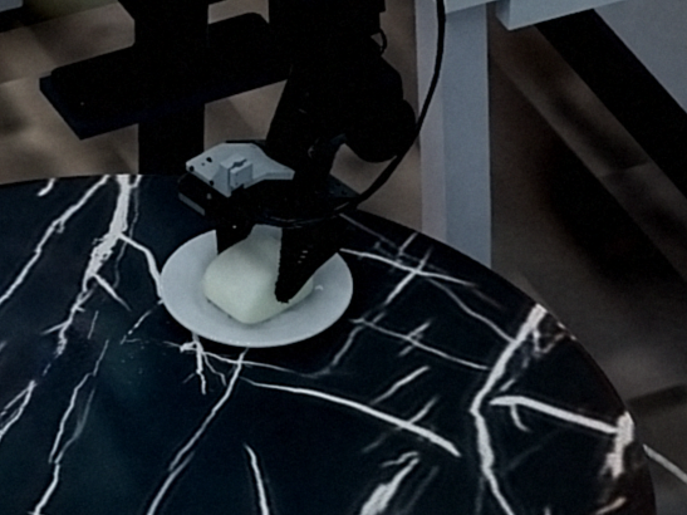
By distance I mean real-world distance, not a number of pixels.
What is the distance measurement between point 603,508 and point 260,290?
34.4 centimetres

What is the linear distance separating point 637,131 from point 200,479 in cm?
164.4

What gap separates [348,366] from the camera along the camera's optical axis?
3.734 m

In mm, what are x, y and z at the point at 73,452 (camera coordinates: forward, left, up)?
(3645, 208, -151)

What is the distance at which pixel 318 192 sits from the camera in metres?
3.714

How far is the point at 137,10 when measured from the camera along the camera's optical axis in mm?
3938

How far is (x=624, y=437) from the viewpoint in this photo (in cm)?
367.3

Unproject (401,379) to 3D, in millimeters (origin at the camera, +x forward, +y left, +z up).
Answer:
(3722, -46, -97)

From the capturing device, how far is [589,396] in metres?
3.711

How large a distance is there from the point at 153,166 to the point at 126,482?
51.0 cm

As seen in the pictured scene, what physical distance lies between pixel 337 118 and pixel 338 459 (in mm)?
263

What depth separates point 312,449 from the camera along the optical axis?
11.988 ft

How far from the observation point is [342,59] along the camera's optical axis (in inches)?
143.98

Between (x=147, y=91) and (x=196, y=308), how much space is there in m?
0.279

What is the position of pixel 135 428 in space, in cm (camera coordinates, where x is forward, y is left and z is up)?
(366.8, 16.2, -13.3)

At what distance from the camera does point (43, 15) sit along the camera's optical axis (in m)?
5.352

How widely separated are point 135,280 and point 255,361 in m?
0.140

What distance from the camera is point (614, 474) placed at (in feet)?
11.937
